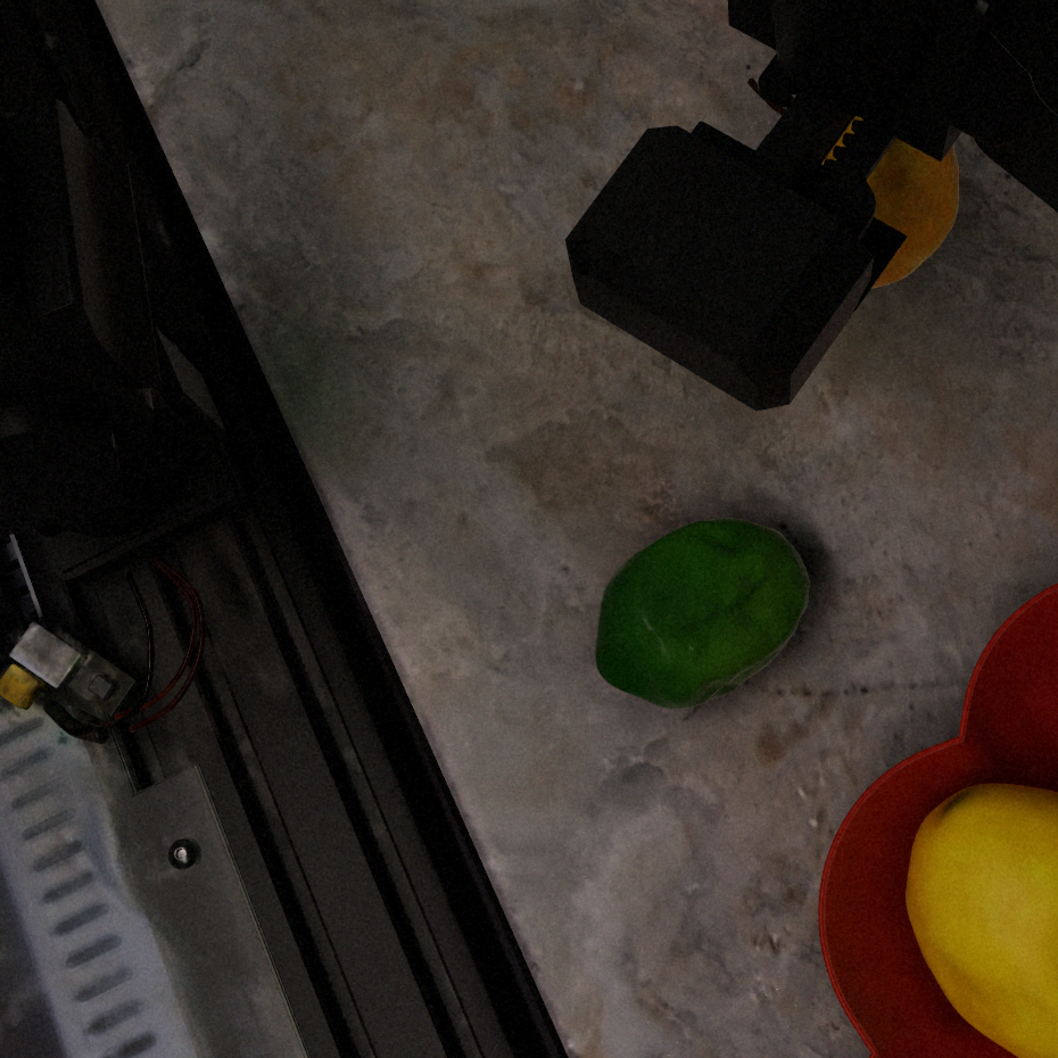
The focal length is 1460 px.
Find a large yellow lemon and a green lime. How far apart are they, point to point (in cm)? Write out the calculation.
Large yellow lemon: pixel (1017, 884), depth: about 36.9 cm
Green lime: pixel (670, 611), depth: about 41.8 cm
Gap in the image plane: about 10.8 cm
Depth gap = 41.8 - 36.9 = 4.9 cm
Distance = sqrt(gap in the image plane^2 + depth gap^2) = sqrt(10.8^2 + 4.9^2) = 11.9 cm
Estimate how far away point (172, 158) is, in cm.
53.0
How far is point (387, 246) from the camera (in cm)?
51.1
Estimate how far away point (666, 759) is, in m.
0.46
